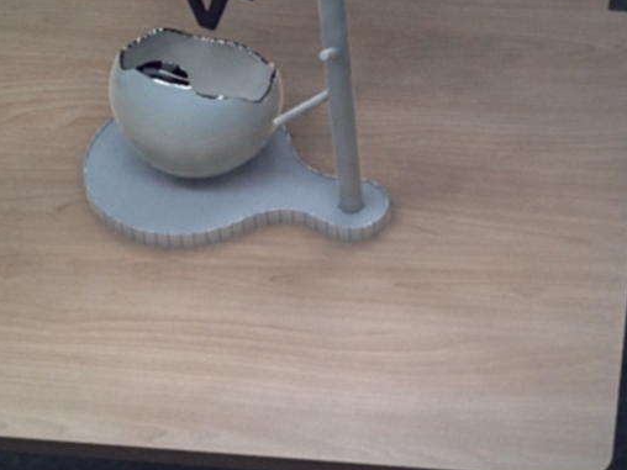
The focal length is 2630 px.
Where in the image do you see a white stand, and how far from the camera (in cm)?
[288, 197], 206.8 cm

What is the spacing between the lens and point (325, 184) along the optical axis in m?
2.075

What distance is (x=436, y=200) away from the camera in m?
2.073

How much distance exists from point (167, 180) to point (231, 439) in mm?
267

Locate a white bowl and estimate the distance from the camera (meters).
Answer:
(233,104), 2.019 meters

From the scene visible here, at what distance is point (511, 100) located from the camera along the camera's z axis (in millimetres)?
2147

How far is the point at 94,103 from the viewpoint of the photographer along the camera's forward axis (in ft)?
7.157

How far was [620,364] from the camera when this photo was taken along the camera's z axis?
194.0 centimetres

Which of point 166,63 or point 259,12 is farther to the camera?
point 259,12

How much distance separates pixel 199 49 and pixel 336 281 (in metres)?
0.243

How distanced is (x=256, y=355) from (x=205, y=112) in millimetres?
194

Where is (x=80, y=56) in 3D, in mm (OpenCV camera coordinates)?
(-197, -152, 2224)

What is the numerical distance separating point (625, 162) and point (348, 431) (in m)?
0.346

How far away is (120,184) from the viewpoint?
2.092 m

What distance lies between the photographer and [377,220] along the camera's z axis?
204.0 cm

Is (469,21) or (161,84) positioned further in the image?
(469,21)

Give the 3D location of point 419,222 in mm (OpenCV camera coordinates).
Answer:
(83, -10, 2057)

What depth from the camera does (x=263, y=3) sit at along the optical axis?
225.5 cm

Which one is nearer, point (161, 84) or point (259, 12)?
point (161, 84)
